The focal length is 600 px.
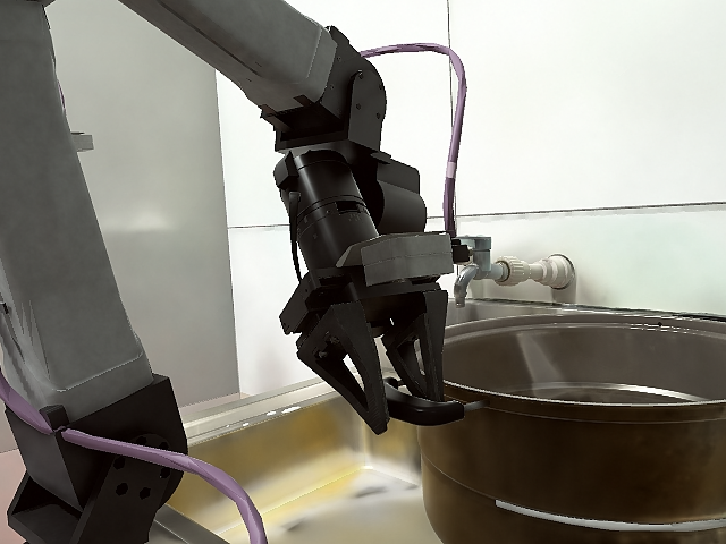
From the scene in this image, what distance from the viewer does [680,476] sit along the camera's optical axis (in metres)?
0.35

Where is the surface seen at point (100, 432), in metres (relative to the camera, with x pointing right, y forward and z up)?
(-0.130, 0.303, -0.080)

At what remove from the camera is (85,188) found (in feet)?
1.01

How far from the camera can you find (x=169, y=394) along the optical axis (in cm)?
33.0

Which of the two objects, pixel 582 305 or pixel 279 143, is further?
pixel 582 305

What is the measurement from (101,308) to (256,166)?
1.11 meters

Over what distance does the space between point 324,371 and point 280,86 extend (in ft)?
0.63

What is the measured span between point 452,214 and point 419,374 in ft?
0.38

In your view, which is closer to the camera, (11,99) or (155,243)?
(11,99)

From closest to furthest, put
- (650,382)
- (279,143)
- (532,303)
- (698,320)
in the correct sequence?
(279,143), (698,320), (650,382), (532,303)

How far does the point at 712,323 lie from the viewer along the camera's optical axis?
0.55 meters

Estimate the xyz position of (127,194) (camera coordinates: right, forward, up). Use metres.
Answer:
(-0.506, 1.307, 0.167)

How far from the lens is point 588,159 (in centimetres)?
82.0

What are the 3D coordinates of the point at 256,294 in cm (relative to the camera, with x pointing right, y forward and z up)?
(-25.1, 143.4, -5.2)

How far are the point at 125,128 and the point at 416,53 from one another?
667 millimetres

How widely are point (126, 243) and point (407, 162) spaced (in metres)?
0.65

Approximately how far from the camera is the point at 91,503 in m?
0.29

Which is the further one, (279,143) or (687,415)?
(279,143)

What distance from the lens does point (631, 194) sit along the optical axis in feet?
2.57

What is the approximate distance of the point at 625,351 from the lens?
61.7cm

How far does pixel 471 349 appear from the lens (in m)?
0.62

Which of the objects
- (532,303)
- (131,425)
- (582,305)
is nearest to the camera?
(131,425)

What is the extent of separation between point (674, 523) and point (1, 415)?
1.16m
